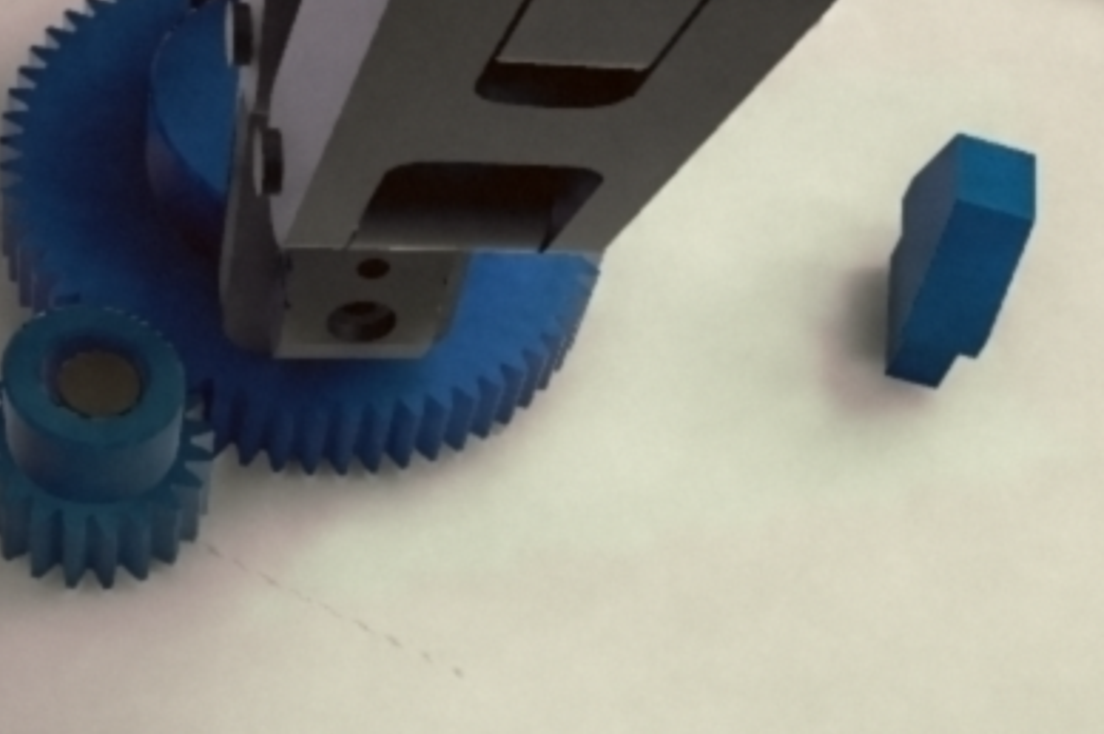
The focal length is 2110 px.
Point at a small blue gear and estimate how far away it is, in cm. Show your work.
Pixel: (106, 493)
Endpoints: (91, 304), (91, 568)
Size in pixels = 568 - 304 = 264 px
Actual size ≈ 2.5 cm
Depth = focal length × actual size / size in pixels = 2110 × 2.5 / 264 = 20.0 cm
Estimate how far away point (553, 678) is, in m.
0.21
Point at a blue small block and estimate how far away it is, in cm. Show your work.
Pixel: (974, 203)
Endpoints: (919, 384), (988, 142)
Size in pixels = √((988 - 919)² + (384 - 142)²) = 252 px
Actual size ≈ 2.9 cm
Depth = focal length × actual size / size in pixels = 2110 × 2.9 / 252 = 24.3 cm
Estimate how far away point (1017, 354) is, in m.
0.25
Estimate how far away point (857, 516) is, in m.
0.23
